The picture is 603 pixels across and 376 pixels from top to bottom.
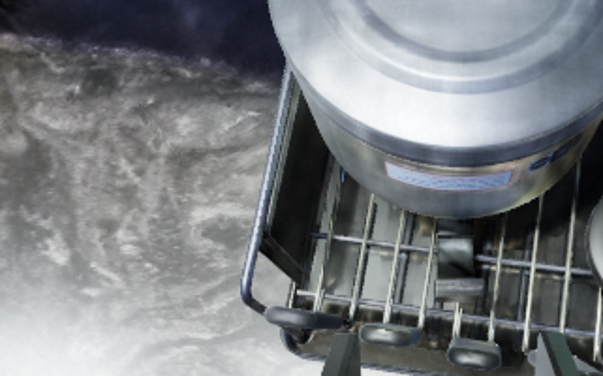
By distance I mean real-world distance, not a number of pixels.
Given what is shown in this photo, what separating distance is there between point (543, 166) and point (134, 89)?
0.391 m

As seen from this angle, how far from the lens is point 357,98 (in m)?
0.234

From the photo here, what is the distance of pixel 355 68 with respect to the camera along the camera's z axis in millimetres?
236

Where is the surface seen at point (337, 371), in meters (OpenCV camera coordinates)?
(0.009, 0.046, 0.138)

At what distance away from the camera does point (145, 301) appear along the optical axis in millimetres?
468

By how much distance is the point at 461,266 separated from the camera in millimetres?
333

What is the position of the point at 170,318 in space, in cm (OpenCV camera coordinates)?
(-9.5, 10.3, 45.8)

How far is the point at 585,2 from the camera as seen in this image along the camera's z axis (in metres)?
0.219

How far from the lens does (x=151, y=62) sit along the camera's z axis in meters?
0.552

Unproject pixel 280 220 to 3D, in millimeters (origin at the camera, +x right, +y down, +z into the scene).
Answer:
(-8, 20, 325)

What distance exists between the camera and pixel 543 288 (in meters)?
0.381

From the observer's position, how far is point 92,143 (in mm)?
533

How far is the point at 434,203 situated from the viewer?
277 millimetres
